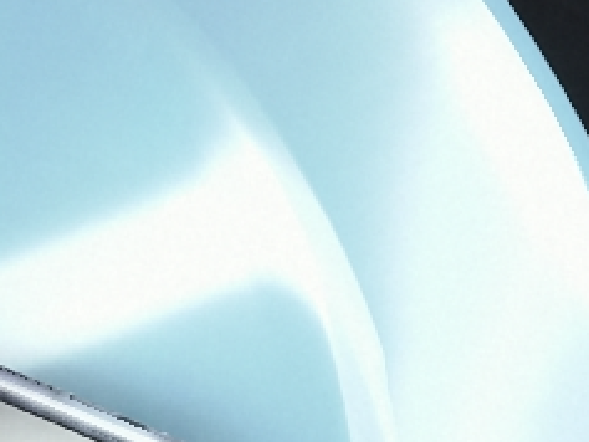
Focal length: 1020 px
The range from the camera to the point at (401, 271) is 96mm.
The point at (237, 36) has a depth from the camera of 108mm.
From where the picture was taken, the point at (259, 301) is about 100mm away.
